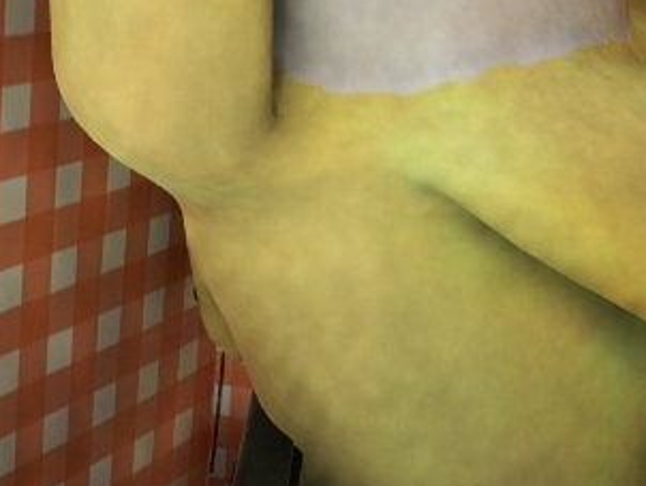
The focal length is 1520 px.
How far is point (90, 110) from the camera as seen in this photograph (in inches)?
5.91

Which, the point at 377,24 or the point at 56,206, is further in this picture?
the point at 56,206

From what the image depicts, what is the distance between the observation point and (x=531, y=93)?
14.9 cm

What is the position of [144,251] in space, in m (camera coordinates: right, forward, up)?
(-0.024, 0.204, -0.001)

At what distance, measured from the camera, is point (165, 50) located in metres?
0.142

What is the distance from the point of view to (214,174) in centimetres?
14.8

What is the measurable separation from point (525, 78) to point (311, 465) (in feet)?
0.173

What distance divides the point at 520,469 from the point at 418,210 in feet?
0.107

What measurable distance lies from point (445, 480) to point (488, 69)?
0.045 meters

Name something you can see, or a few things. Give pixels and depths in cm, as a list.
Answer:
- yellow plush toy (413, 161): 14.8 cm

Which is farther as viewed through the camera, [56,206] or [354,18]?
[56,206]

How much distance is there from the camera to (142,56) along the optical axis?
0.471 feet

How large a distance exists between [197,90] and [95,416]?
0.072 m

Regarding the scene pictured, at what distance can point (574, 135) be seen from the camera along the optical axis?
0.147 m

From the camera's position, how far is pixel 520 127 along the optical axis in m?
0.147

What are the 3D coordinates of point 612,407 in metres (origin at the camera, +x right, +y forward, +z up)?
(0.032, 0.167, -0.018)

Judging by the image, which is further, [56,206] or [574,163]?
[56,206]

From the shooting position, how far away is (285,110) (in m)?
0.150
